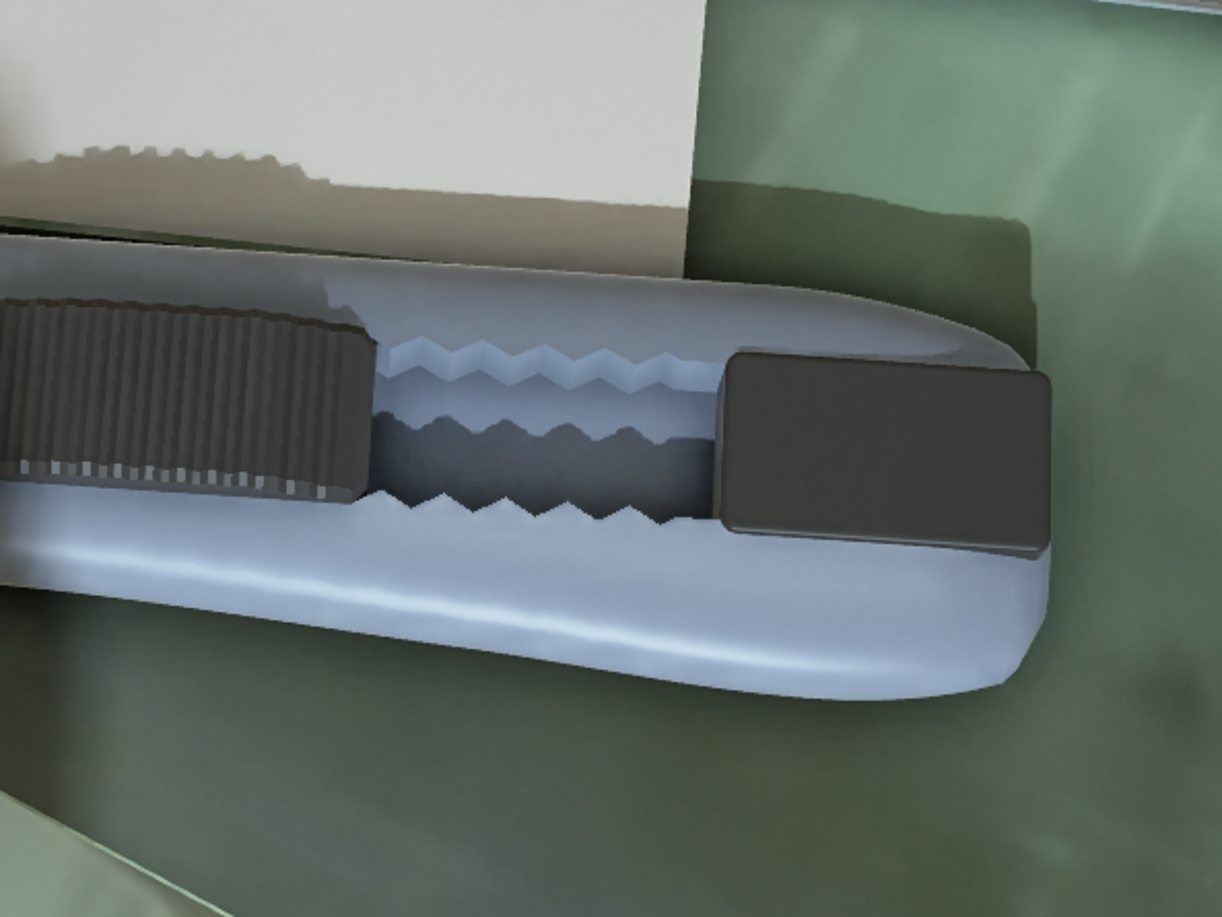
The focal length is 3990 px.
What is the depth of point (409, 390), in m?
0.29
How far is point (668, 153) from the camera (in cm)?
30.0
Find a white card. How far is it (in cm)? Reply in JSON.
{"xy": [303, 114], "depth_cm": 30.1}
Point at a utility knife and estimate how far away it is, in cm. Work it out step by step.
Location: (233, 437)
Endpoints: (374, 634), (417, 262)
Size in pixels = √((417 − 374)² + (634 − 262)²) = 374 px
True size ≈ 2.8 cm
Distance = focal length × true size ÷ size in pixels = 3990 × 2.8 ÷ 374 = 29.9 cm
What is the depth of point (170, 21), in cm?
30.3
